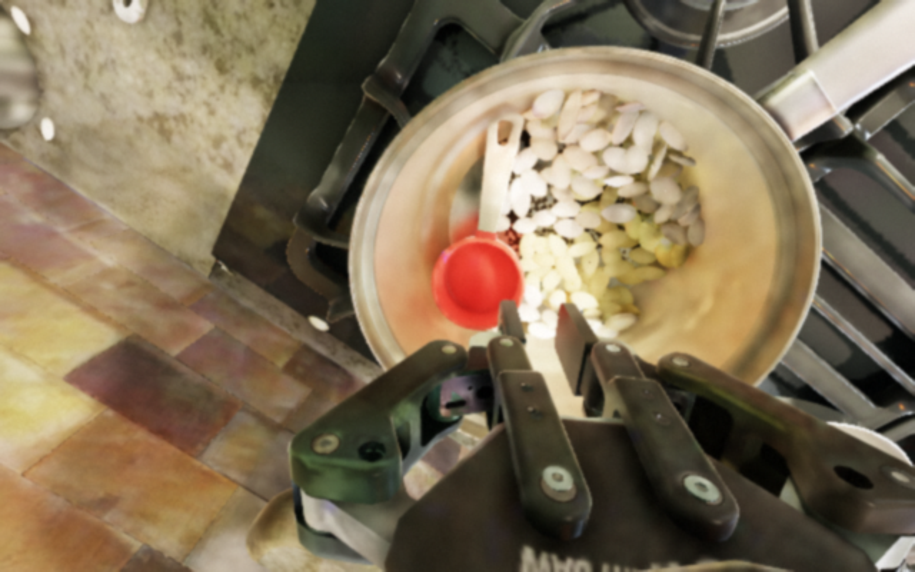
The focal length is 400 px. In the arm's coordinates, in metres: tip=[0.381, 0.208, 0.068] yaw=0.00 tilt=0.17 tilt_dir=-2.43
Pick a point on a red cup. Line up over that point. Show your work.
Red cup: at (475, 259)
Where the gripper would land: (534, 252)
Error right in the image ≈ -0.035 m
Error up in the image ≈ -0.007 m
Image right, in the arm's axes = (cos(yaw), sin(yaw)) = (cos(0.00), sin(0.00)) = (1.000, 0.000)
Image up, in the arm's axes = (-sin(yaw), cos(yaw)) = (0.000, 1.000)
Move = error right * image right + error up * image up = -0.035 * (1.000, 0.000) + (-0.007) * (0.000, 1.000) = (-0.035, -0.007) m
Target = tip + move = (0.381, 0.208) + (-0.035, -0.007) = (0.346, 0.201) m
Distance to move = sqrt((-0.035)^2 + (-0.007)^2) = 0.036 m
Lined up before moving (within 0.02 m)? 0.036 >= 0.02, so no
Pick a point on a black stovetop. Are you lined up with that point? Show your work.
Black stovetop: at (421, 32)
Where the gripper would land: (534, 252)
Error right in the image ≈ -0.079 m
Error up in the image ≈ 0.116 m
Image right, in the arm's axes = (cos(yaw), sin(yaw)) = (cos(0.00), sin(0.00)) = (1.000, 0.000)
Image up, in the arm's axes = (-sin(yaw), cos(yaw)) = (0.000, 1.000)
Move = error right * image right + error up * image up = -0.079 * (1.000, 0.000) + 0.116 * (0.000, 1.000) = (-0.079, 0.116) m
Target = tip + move = (0.381, 0.208) + (-0.079, 0.116) = (0.302, 0.324) m
Distance to move = sqrt((-0.079)^2 + 0.116^2) = 0.140 m
Lined up (within 0.02 m)? 0.140 >= 0.02, so no
